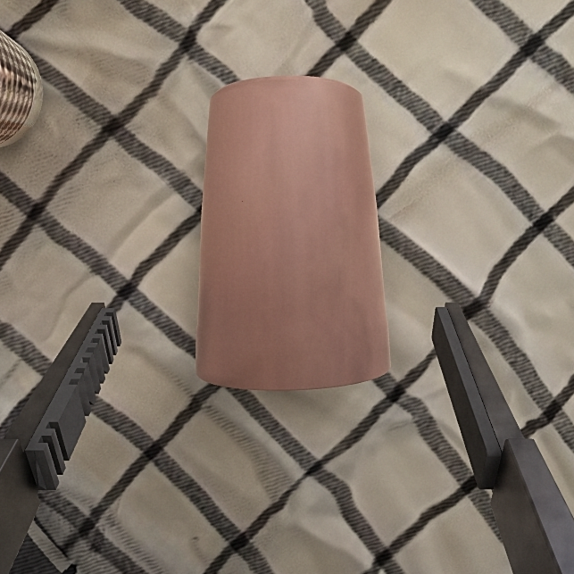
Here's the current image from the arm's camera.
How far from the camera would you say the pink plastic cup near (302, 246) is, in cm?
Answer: Maybe 19.2 cm.
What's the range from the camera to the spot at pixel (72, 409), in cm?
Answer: Roughly 13.7 cm from the viewpoint.
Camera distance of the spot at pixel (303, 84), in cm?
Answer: It's about 19.4 cm away.
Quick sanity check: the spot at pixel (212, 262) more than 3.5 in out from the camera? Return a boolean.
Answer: true
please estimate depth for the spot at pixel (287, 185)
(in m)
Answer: Approximately 0.192 m.
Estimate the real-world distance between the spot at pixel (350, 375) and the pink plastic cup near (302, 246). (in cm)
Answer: It's about 4.6 cm.
